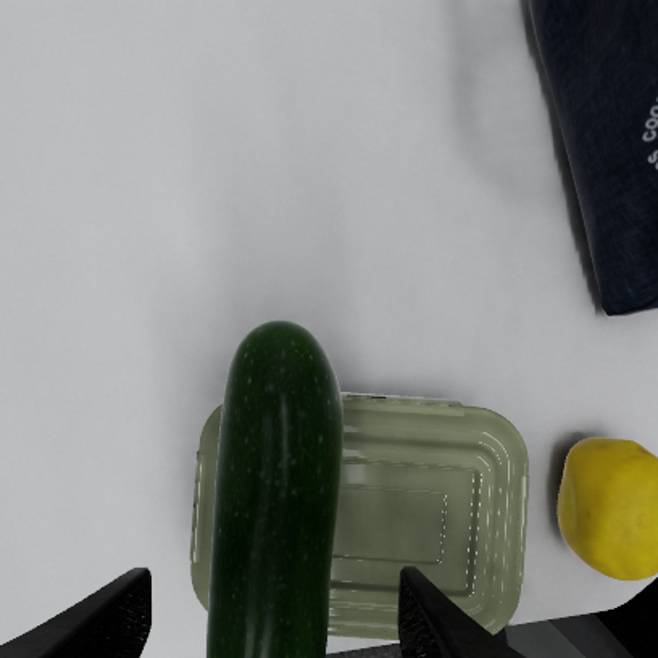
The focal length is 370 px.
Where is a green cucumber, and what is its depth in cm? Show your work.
Location: (291, 610)
Endpoints: (211, 541), (332, 551)
Size in the image = sqrt((332 - 211)^2 + (551 - 541)^2) = 121 px
Physical size ≈ 4.0 cm
Distance from the camera = focal length * physical size / size in the image = 370 * 4.0 / 121 = 12.2 cm
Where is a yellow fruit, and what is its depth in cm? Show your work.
Location: (599, 521)
Endpoints: (618, 438), (618, 580)
Size in the image = 580 - 438 = 142 px
Physical size ≈ 6.8 cm
Distance from the camera = focal length * physical size / size in the image = 370 * 6.8 / 142 = 17.7 cm
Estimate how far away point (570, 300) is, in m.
0.21
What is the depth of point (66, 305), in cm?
21.5
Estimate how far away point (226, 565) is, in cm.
11.8
